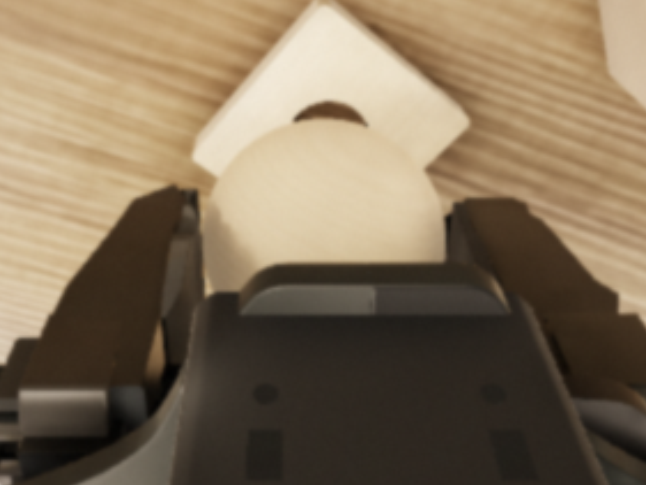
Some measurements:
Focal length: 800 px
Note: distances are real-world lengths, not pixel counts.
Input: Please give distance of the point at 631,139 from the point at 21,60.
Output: 142 mm.
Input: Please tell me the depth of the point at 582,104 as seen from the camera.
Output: 186 mm.
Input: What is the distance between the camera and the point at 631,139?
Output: 191 mm.
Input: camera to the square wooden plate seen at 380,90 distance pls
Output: 172 mm.
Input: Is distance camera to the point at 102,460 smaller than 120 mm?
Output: Yes.
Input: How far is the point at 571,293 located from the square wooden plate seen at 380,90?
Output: 78 mm.
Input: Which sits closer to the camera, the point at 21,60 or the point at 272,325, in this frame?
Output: The point at 272,325.
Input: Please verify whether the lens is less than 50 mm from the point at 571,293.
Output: No.
